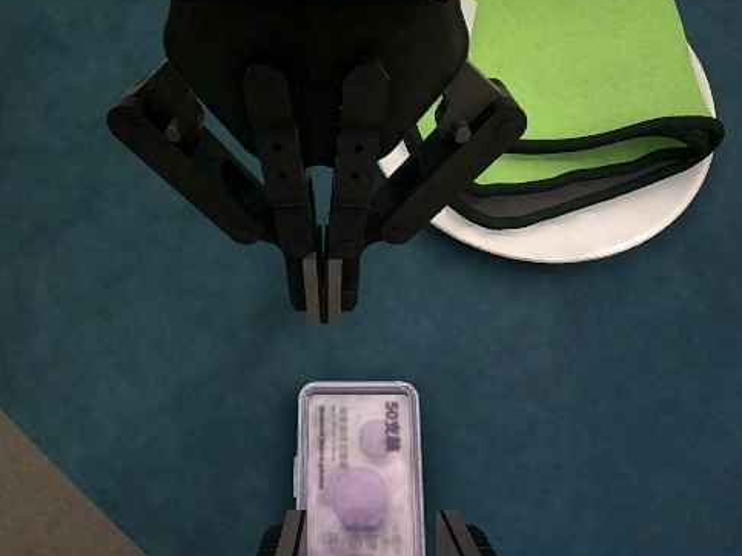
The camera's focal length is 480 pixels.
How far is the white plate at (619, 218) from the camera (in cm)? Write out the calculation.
True span ≈ 12.9 cm
Opposite edges: (465, 244), (694, 197)
Span in the image = √((694 - 465)² + (244 - 197)²) = 234 px
Depth = focal length · true span / span in the image = 480 · 12.9 / 234 = 26.5 cm
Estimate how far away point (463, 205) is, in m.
0.26
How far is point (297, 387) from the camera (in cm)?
25.3
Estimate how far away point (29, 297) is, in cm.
26.5
